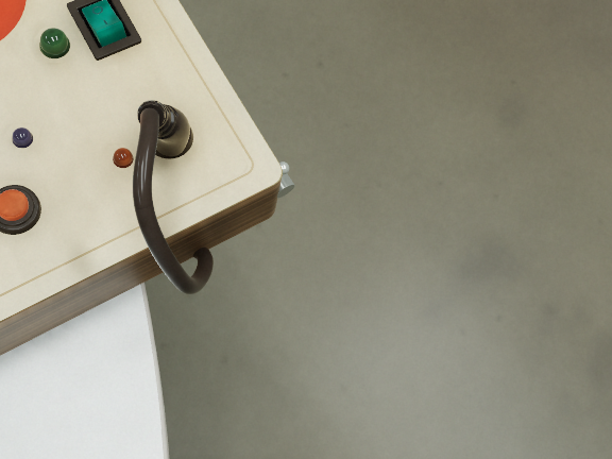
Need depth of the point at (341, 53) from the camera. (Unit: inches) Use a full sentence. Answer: From where the picture was taken, the point at (341, 53) is about 46.8 inches away.
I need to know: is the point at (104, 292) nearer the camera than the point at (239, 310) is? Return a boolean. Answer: true
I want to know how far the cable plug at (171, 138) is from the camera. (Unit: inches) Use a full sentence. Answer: The z-distance from the camera to the cable plug at (171, 138) is 10.8 inches.
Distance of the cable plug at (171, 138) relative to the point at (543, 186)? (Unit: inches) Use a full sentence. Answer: The vector from the point at (543, 186) to the cable plug at (171, 138) has a length of 36.8 inches.
